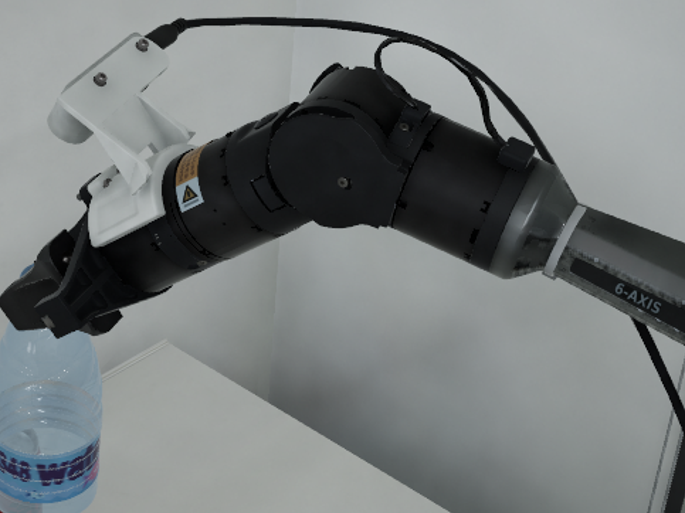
Q: Judging from the image, how far is the clear blue water bottle at (57, 415) from the surface at (392, 102) (metres)?
A: They're about 0.283m apart.
Q: Compute the norm of the vector from the surface at (0, 58) to the surface at (471, 254). Measure in metres.
A: approx 0.519m
Q: Find the distance between the surface at (370, 169) and the surface at (122, 271). Measure in metres.
A: It comes to 0.161m.
